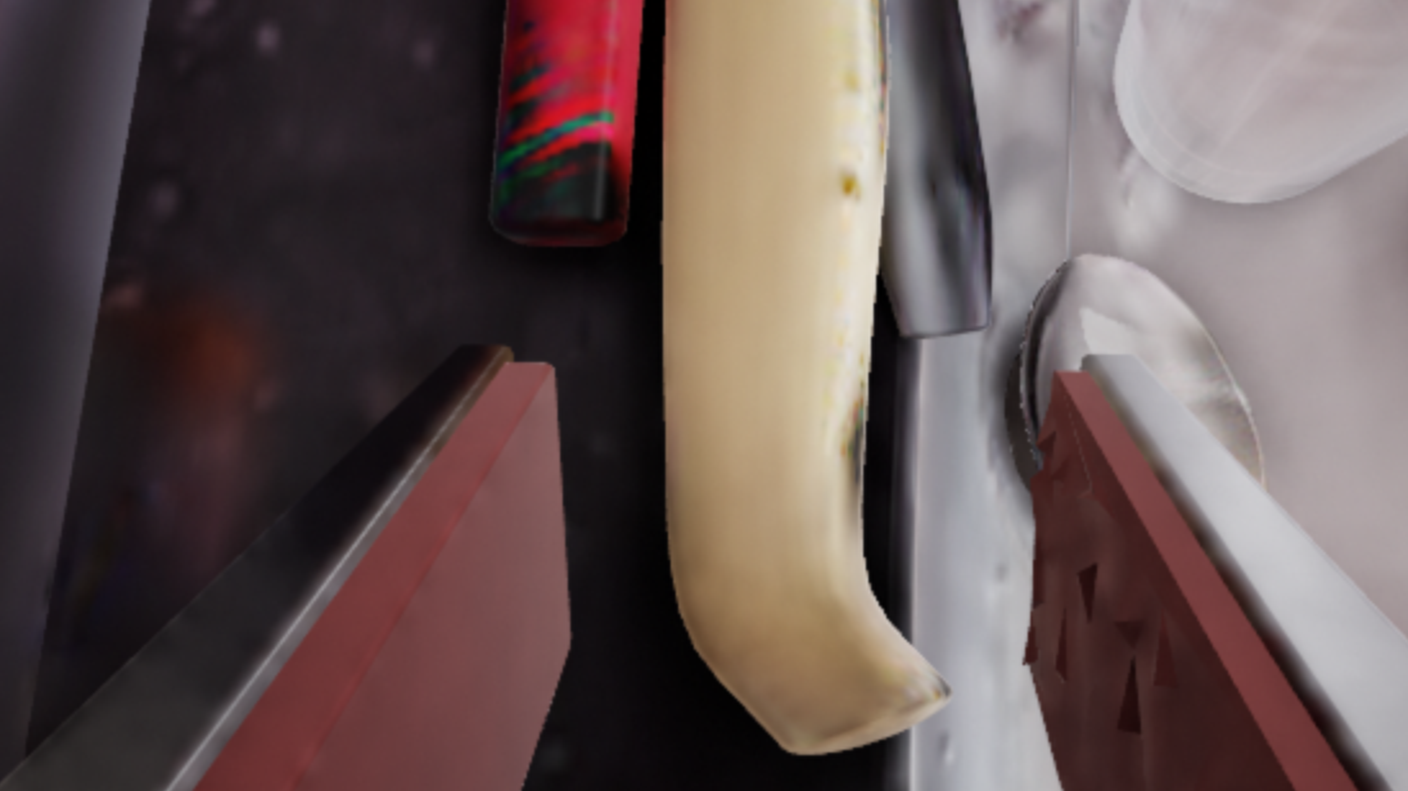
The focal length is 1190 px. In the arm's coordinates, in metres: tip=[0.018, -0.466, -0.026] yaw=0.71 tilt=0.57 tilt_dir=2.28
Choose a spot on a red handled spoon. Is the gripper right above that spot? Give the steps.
Red handled spoon: pixel (597, 29)
Spot straight below the gripper: (793, 525)
Error right in the image ≈ -0.017 m
Error up in the image ≈ 0.042 m
Image right, in the arm's axes = (cos(yaw), sin(yaw)) = (cos(0.71), sin(0.71)) = (0.758, 0.652)
Image up, in the arm's axes = (-sin(yaw), cos(yaw)) = (-0.652, 0.758)
Move = error right × image right + error up × image up = -0.017 × (0.758, 0.652) + 0.042 × (-0.652, 0.758) = (-0.040, 0.021) m
Goal = tip + move = (0.018, -0.466) + (-0.040, 0.021) = (-0.022, -0.445) m
Distance to move = √((-0.040)² + 0.021²) = 0.045 m
Lined up (within 0.02 m)? 0.045 ≥ 0.02, so no
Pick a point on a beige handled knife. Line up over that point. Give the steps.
Beige handled knife: pixel (800, 91)
Spot straight below the gripper: (793, 525)
Error right in the image ≈ 0.000 m
Error up in the image ≈ 0.034 m
Image right, in the arm's axes = (cos(yaw), sin(yaw)) = (cos(0.71), sin(0.71)) = (0.758, 0.652)
Image up, in the arm's axes = (-sin(yaw), cos(yaw)) = (-0.652, 0.758)
Move = error right × image right + error up × image up = 0.000 × (0.758, 0.652) + 0.034 × (-0.652, 0.758) = (-0.022, 0.026) m
Goal = tip + move = (0.018, -0.466) + (-0.022, 0.026) = (-0.004, -0.440) m
Distance to move = √((-0.022)² + 0.026²) = 0.034 m
Lined up already (within 0.02 m)? 0.034 ≥ 0.02, so no
